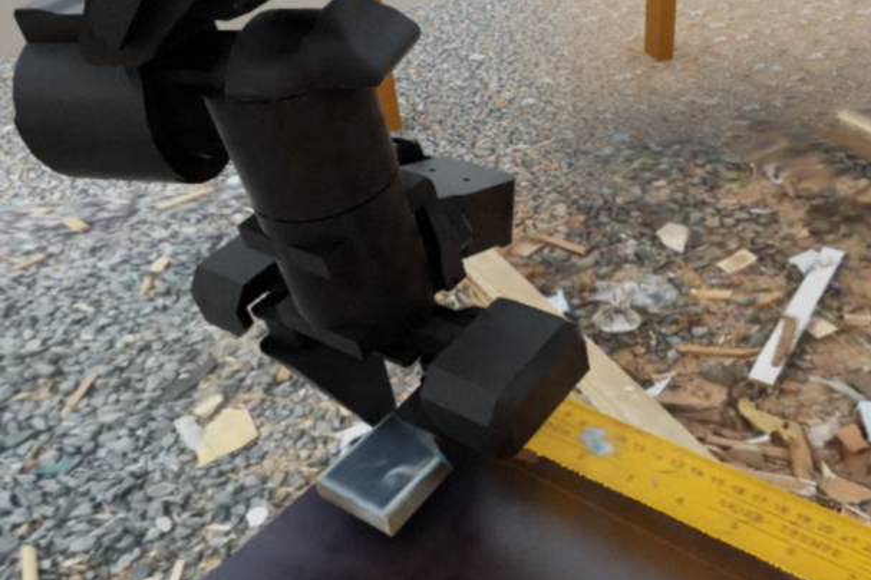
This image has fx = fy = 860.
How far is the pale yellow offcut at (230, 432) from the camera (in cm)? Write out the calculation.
Real span ≈ 6.3 cm
Endpoints: (208, 447), (245, 423)
Span in pixels = sqrt((245 - 208)^2 + (447 - 423)^2) = 44 px
Depth = focal length * real span / span in pixels = 860 * 6.3 / 44 = 123.1 cm
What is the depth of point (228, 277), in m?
0.384
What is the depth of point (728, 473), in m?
0.401
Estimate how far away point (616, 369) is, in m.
1.223
